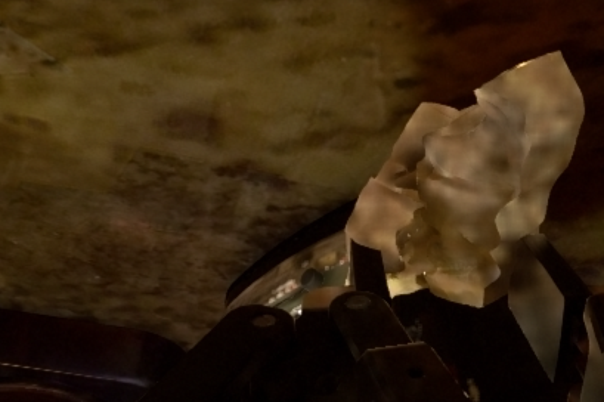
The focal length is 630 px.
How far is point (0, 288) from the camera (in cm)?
42.4
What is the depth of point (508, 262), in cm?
16.3
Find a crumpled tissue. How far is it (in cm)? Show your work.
Position in the image: (421, 217)
Opposite edges: (400, 135), (546, 210)
Size in pixels = sqrt((546 - 400)**2 + (210 - 135)**2) = 164 px
True size ~ 4.3 cm
Distance = focal length * true size / size in pixels = 630 * 4.3 / 164 = 16.5 cm
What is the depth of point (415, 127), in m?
0.170
